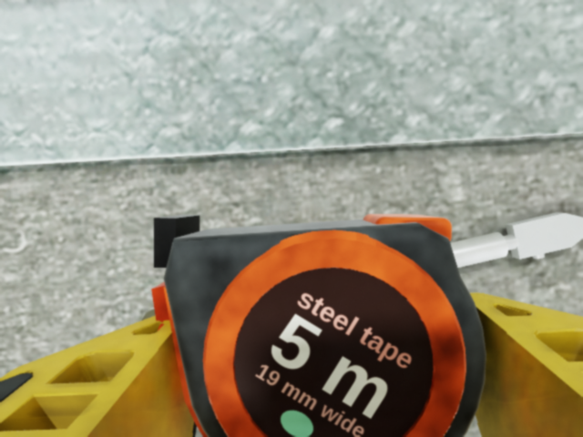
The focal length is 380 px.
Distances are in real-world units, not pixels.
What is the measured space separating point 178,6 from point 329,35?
0.202 ft

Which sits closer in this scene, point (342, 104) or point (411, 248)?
point (411, 248)

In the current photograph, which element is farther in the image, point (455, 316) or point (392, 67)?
point (392, 67)

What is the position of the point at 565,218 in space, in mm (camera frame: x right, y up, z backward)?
(109, 0, -150)

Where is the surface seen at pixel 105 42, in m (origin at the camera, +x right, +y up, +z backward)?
(-0.076, 0.072, -0.153)

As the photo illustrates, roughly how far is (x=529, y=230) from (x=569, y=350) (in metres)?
0.092

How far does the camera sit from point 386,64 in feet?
0.496

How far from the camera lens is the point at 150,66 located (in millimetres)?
153

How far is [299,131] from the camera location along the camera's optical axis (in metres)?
0.154

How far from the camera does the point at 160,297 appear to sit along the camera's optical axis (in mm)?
84

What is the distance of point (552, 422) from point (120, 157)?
0.520ft

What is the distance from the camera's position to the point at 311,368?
0.074m

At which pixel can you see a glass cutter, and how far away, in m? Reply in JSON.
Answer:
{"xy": [533, 237], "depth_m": 0.150}

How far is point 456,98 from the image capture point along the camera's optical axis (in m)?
0.151

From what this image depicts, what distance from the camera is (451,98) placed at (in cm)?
15.1

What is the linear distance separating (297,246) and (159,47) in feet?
0.403

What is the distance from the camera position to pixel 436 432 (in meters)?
0.073
